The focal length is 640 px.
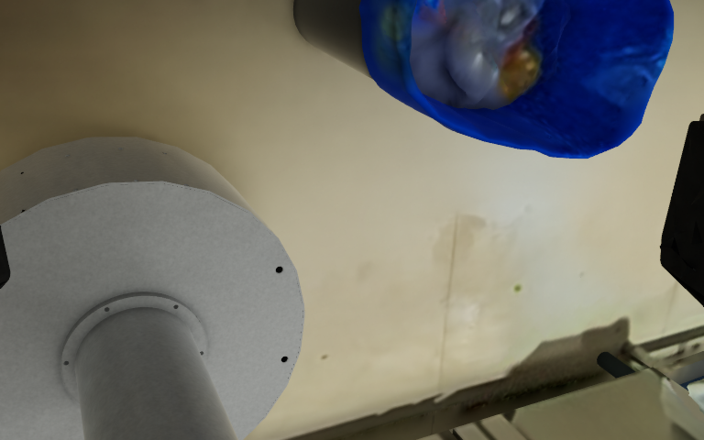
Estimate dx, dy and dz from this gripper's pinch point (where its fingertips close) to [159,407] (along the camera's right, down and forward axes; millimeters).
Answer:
(-201, 201, 586)

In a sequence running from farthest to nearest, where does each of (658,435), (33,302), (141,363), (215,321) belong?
(658,435) > (215,321) > (33,302) > (141,363)

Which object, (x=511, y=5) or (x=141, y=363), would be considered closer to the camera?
(x=141, y=363)

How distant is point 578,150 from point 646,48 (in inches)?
6.59

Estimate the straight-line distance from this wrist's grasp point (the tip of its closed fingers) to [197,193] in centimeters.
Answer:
78.7

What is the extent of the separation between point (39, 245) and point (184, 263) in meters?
0.182

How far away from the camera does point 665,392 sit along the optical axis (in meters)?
1.642

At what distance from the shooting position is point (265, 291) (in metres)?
0.953

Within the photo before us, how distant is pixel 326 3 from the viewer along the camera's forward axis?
932 millimetres

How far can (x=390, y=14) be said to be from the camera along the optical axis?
69.2 centimetres

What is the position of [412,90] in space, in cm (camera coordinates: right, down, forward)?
(6.8, -14.6, 72.0)

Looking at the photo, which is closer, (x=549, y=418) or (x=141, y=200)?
(x=141, y=200)

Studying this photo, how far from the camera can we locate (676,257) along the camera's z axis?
0.091 meters

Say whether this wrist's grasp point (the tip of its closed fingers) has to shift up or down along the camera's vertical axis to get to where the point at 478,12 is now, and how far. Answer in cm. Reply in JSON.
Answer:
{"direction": "up", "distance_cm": 27.1}

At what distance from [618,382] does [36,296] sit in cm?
143.1

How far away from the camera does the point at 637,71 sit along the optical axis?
2.895 ft

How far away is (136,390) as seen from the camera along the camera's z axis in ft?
2.309

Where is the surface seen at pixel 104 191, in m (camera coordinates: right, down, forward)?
(-0.308, -0.036, 0.796)

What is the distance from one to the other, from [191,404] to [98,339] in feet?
0.648

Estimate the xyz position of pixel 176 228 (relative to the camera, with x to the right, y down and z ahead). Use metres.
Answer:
(-0.234, 0.012, 0.855)

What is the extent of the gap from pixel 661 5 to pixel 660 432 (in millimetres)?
1068

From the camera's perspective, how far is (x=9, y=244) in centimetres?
77.0

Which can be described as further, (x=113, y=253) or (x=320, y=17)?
(x=320, y=17)

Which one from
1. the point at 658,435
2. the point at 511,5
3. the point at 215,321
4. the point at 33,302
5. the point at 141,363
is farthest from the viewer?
the point at 658,435

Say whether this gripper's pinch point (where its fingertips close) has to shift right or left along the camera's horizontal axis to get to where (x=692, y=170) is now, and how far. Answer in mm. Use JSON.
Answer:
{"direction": "right", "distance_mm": 48}

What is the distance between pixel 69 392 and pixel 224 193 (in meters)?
0.338

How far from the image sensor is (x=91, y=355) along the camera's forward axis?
2.621 feet
